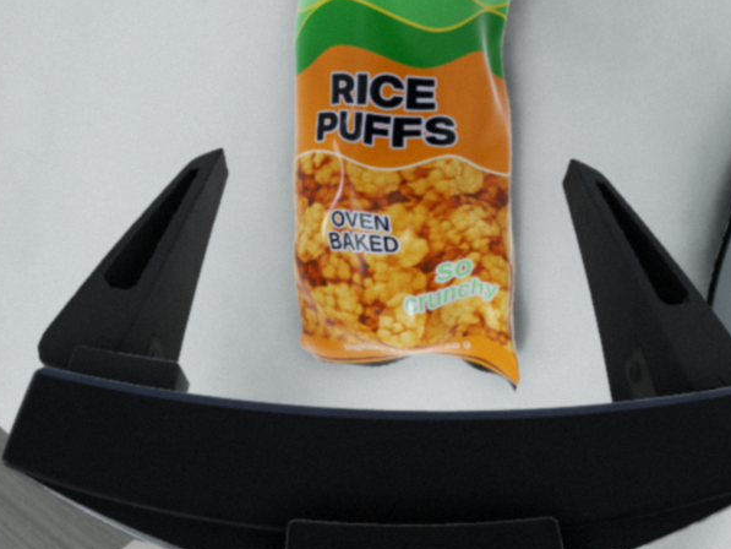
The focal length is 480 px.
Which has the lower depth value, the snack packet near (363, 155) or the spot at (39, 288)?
The snack packet near (363, 155).
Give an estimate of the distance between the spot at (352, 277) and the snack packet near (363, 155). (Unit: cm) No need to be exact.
4 cm.
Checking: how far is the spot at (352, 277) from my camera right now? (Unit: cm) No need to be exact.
17 cm.
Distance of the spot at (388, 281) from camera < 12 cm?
No.
